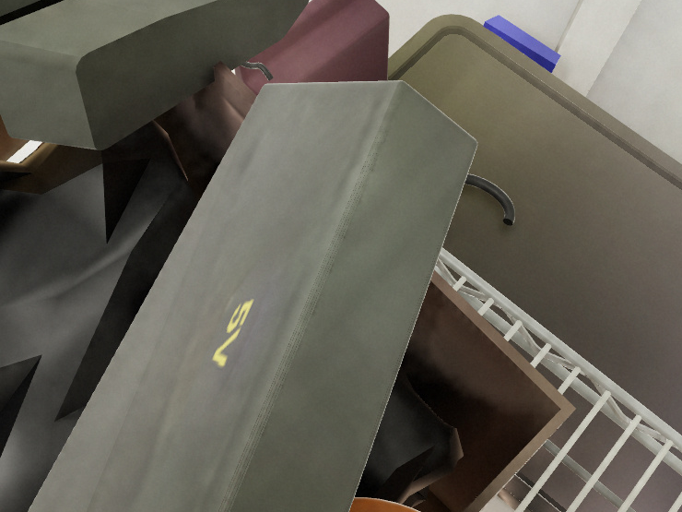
sensor-to-grey-green case at <152, 56> distance: 25 centimeters
the spot at pixel <210, 332> depth value: 18 centimeters
the spot at pixel <114, 284> vs the spot at pixel <424, 117> farther: The spot at pixel <114, 284>
the spot at pixel <671, 431> depth from viewpoint: 46 centimeters
distance camera to the spot at pixel <508, 303>: 48 centimeters
shallower of the spot at pixel <432, 434> and the spot at pixel <453, 197>: The spot at pixel <453, 197>
